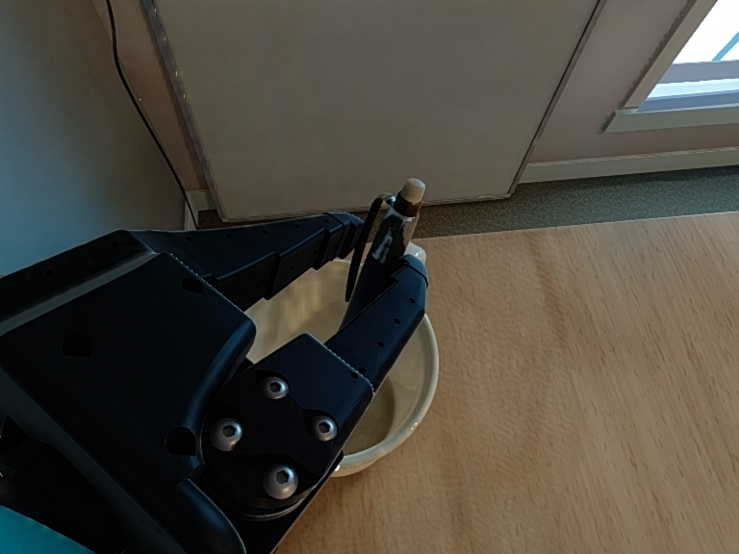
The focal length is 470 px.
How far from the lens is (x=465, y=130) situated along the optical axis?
1.171 metres

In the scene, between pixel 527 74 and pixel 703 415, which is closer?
pixel 703 415

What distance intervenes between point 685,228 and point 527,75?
0.851 m

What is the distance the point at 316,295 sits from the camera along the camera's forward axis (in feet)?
0.668

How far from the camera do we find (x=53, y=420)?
0.062 meters

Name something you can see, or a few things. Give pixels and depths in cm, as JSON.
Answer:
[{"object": "dark blue pen", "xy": [394, 225], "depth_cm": 13.1}]

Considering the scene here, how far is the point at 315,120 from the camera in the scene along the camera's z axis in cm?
107.8

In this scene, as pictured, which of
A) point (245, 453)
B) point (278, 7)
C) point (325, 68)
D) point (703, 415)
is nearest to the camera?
point (245, 453)

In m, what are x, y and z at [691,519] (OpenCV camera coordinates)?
(0.166, 0.126, 0.241)

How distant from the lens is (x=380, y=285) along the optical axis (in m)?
0.145

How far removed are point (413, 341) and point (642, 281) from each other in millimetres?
197

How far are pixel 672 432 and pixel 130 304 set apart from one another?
0.290m

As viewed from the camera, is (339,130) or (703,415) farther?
(339,130)

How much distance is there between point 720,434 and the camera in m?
0.261

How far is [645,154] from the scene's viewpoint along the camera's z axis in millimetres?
1439

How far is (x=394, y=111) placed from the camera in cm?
108.6

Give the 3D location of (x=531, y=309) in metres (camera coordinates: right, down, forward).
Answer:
(0.101, 0.020, 0.289)

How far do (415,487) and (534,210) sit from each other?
132.2 centimetres
